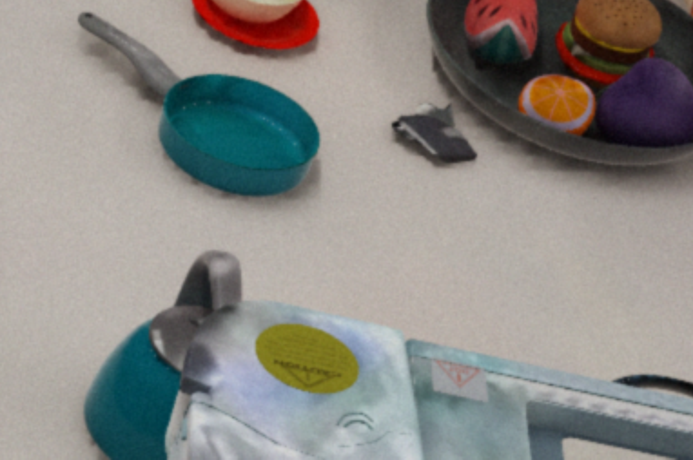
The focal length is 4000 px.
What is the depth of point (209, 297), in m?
2.550
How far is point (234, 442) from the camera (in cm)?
221.1
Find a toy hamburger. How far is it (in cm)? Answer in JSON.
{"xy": [595, 49], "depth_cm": 300.4}
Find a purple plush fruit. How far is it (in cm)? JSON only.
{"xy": [630, 113], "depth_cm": 292.3}
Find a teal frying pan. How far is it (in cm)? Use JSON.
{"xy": [236, 129], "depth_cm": 284.3}
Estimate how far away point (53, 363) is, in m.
2.568
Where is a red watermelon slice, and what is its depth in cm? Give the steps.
Pixel: (512, 35)
Opposite edges: (469, 1), (536, 1)
Span in pixels = 536 - 469 = 67 px
True span ≈ 5.1 cm
Depth = focal length · true span / span in pixels = 4000 · 5.1 / 67 = 304.5 cm
